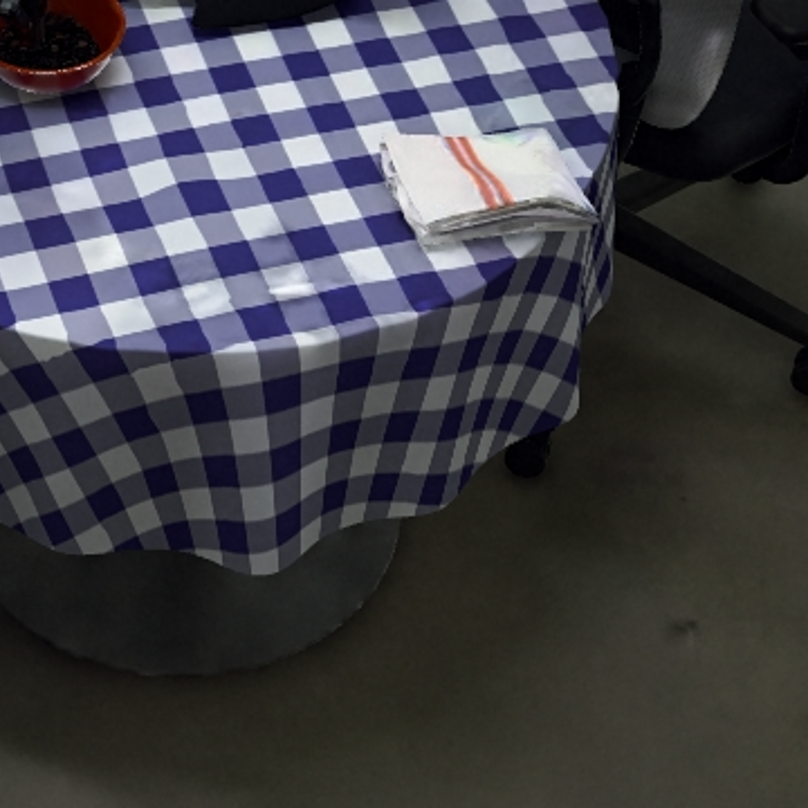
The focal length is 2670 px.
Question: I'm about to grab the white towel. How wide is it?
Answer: about 0.18 meters

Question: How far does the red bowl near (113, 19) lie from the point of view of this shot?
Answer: about 2.79 meters

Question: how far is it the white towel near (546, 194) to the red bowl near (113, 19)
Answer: about 0.51 meters

